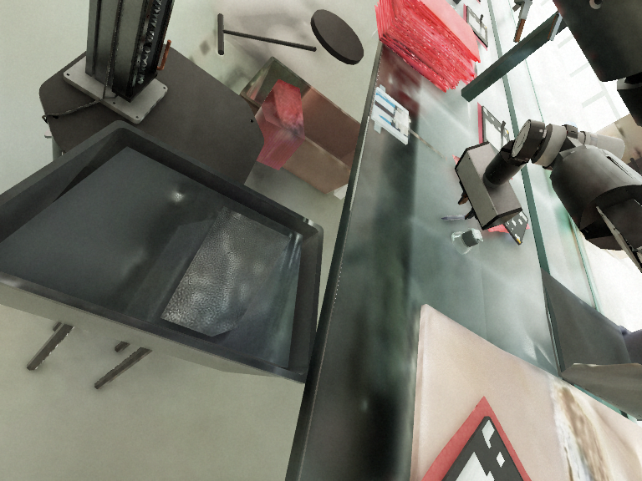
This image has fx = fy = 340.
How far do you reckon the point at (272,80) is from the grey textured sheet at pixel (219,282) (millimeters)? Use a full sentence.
The straight-line distance between the point at (272,80) and the grey textured sheet at pixel (219,282) is 1269 millimetres.
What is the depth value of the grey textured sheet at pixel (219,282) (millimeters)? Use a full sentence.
The grey textured sheet at pixel (219,282) appears at a camera distance of 562 millimetres.
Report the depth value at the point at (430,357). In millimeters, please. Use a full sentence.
The distance between the lens and the point at (430,357) is 562 millimetres.
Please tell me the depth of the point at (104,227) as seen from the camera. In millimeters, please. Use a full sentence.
Relative to the camera, the point at (104,227) sits at a depth of 515 millimetres.
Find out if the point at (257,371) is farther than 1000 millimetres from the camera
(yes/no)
No.
